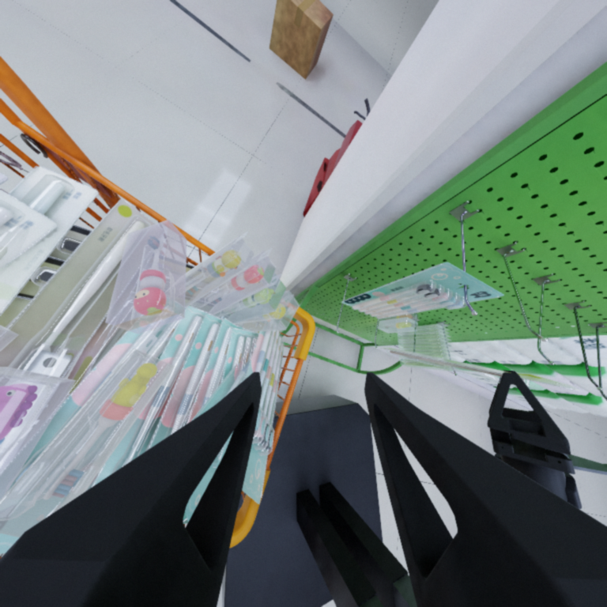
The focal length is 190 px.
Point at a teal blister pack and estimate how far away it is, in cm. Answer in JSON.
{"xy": [411, 291], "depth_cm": 29.9}
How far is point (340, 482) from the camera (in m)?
0.77
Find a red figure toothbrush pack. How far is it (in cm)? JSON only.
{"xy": [159, 279], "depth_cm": 18.0}
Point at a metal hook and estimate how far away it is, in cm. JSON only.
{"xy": [504, 250], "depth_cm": 34.5}
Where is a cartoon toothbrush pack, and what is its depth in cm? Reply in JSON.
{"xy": [17, 514], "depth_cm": 12.4}
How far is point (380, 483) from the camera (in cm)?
109.5
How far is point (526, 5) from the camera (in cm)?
20.1
